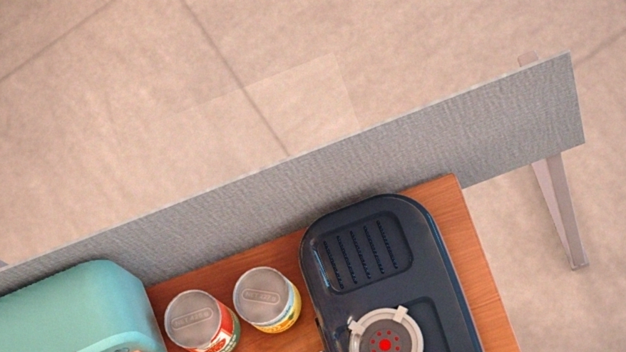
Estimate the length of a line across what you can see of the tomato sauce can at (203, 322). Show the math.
Real span: about 6.4 cm
Opposite edges: (188, 350), (216, 299)
Span in pixels = sqrt((216 - 188)^2 + (350 - 299)^2) = 58 px
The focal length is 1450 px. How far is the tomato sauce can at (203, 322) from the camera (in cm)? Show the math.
Depth = focal length * real span / span in pixels = 1450 * 6.4 / 58 = 160.0 cm
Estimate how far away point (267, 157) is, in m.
2.491
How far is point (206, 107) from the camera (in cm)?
254.2
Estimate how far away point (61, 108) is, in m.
2.610
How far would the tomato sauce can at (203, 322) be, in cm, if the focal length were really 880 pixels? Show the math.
Depth = focal length * real span / span in pixels = 880 * 6.4 / 58 = 97.1 cm
